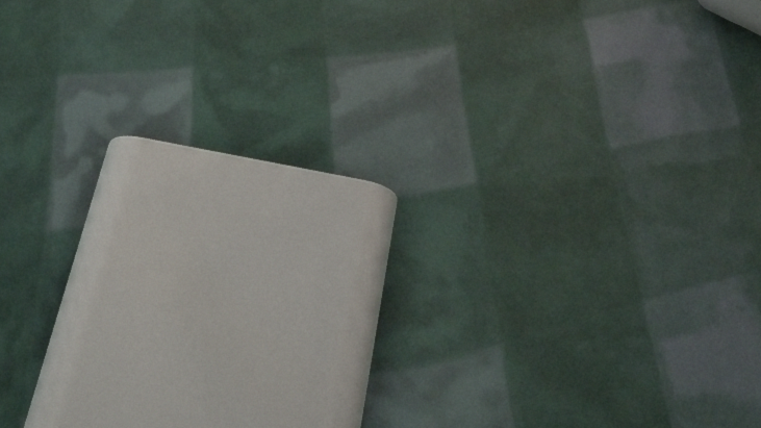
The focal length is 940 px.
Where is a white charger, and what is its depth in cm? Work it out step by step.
Pixel: (176, 248)
Edge pixels: (58, 312), (369, 370)
Span in the image = √((369 − 58)² + (370 − 312)²) = 316 px
Actual span ≈ 5.1 cm
Depth = focal length × actual span ÷ span in the image = 940 × 5.1 ÷ 316 = 15.2 cm
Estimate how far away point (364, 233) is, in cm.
15.8
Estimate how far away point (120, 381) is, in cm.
14.6
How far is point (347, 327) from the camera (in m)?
0.152
